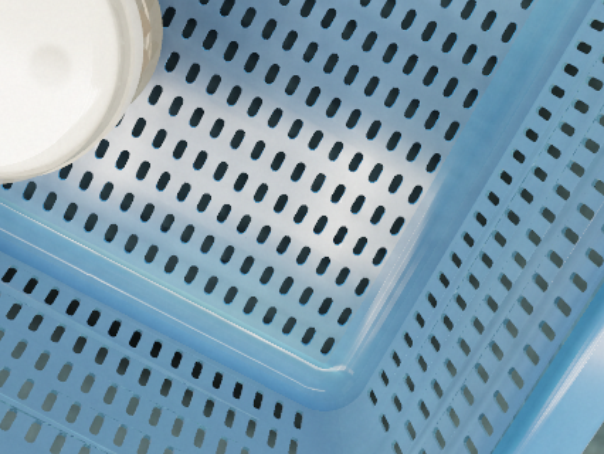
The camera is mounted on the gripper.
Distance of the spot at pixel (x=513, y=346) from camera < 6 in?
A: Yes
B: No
B

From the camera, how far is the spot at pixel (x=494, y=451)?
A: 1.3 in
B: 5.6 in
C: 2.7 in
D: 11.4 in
D

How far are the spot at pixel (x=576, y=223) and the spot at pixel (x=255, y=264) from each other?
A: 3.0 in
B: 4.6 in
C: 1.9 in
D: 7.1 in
B

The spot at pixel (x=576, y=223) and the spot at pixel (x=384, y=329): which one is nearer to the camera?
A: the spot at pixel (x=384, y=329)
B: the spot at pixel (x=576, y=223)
B

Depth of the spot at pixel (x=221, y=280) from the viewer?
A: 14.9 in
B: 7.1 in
A

